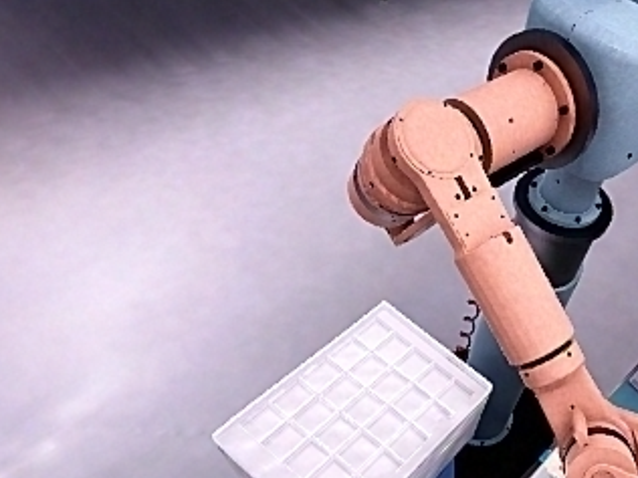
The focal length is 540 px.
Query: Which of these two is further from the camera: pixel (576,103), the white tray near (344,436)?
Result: white tray near (344,436)
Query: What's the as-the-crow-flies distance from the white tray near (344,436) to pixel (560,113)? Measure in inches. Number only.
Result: 25.0
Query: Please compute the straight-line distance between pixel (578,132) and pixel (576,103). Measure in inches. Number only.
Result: 1.3
